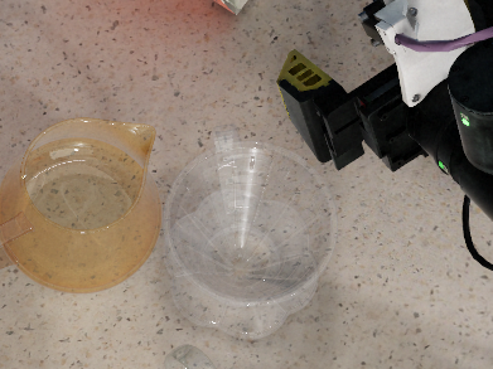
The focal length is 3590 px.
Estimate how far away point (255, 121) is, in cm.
227.7
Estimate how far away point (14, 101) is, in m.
2.278
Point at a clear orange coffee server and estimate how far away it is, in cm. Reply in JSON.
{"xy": [44, 212], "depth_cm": 225.0}
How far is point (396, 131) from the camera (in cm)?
215.6
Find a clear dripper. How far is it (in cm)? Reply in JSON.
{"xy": [284, 223], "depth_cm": 220.9}
